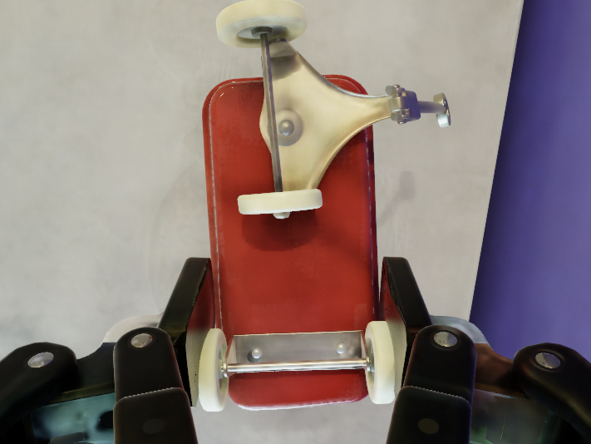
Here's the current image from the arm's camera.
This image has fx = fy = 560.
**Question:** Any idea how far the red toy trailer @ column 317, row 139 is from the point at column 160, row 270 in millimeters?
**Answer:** ~99 mm

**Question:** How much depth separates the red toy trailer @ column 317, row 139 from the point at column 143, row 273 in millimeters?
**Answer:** ~66 mm

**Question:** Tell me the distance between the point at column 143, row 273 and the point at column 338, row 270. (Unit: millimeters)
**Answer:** ~94 mm

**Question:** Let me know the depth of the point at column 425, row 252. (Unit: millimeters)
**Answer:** ~260 mm

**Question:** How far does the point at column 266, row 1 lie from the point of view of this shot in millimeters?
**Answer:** ~127 mm

